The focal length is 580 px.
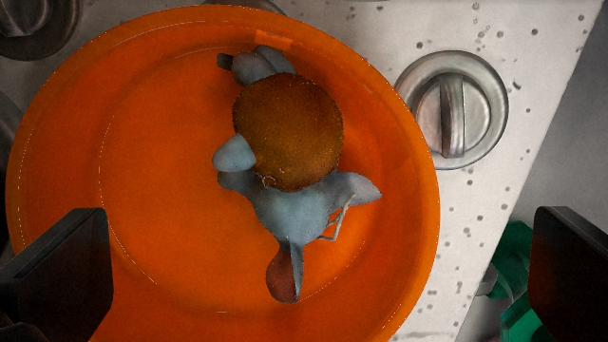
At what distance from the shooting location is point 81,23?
249mm

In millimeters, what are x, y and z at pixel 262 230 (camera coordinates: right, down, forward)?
(-18, 26, 258)

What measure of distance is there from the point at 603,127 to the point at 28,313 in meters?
0.90

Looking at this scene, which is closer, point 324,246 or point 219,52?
point 219,52

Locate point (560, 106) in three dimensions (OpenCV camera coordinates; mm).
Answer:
(369, -92, 837)

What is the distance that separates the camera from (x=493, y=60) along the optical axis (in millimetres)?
251

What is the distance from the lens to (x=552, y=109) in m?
0.26

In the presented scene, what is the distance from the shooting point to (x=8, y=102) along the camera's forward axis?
26.0 cm

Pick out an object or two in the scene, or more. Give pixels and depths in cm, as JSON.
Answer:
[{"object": "plush toy", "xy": [296, 173], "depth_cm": 20.4}, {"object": "stove knob", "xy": [462, 112], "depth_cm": 24.0}]

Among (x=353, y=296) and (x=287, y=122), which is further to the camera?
(x=353, y=296)

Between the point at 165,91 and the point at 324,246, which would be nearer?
the point at 165,91

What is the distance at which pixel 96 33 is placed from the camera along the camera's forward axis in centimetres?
25.0

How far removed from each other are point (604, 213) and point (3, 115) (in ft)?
2.89

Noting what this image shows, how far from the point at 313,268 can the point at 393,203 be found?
5.1cm

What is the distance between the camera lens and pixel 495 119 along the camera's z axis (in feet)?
0.84

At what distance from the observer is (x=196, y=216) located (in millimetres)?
257

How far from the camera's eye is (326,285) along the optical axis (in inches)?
10.53

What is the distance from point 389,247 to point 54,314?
0.555 feet
